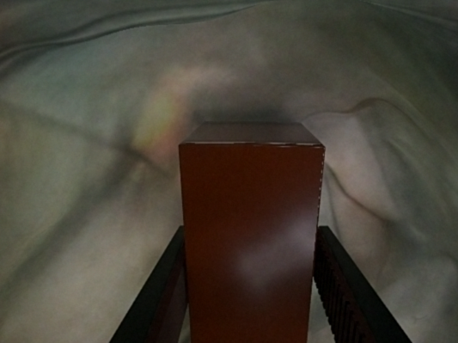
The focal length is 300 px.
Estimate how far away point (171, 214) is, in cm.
16.1
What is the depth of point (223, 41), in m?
0.123
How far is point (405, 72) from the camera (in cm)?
10.2
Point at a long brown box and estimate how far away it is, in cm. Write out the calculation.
Pixel: (257, 235)
Edges: (183, 232), (317, 232)
Apparent size = 317 − 183 = 134 px
True size ≈ 4.6 cm
Depth = focal length × true size ÷ apparent size = 300 × 4.6 ÷ 134 = 10.3 cm
